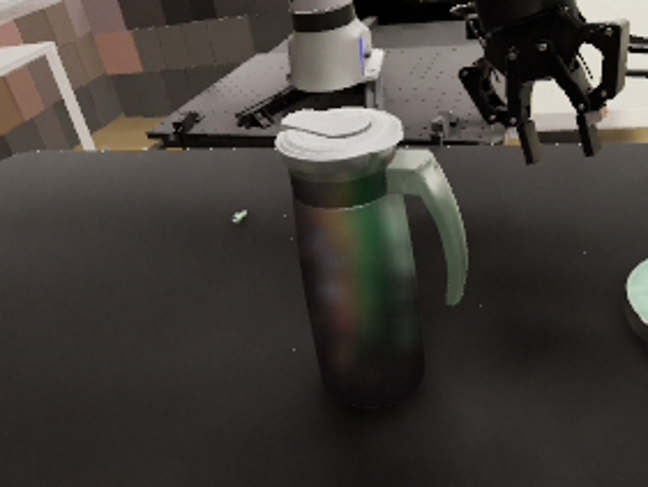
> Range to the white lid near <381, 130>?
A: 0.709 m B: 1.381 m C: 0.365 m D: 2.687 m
C: 0.365 m
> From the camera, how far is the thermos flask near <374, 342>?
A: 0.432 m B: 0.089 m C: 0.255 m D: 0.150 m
A: 0.432 m
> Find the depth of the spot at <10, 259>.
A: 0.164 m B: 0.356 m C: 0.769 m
C: 0.769 m
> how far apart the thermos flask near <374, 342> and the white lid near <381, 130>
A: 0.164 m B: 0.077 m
A: 0.164 m
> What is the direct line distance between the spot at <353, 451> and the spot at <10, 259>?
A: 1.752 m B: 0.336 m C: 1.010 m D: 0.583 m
D: 0.583 m
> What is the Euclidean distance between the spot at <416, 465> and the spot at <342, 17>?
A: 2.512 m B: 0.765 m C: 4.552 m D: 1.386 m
B: 0.765 m
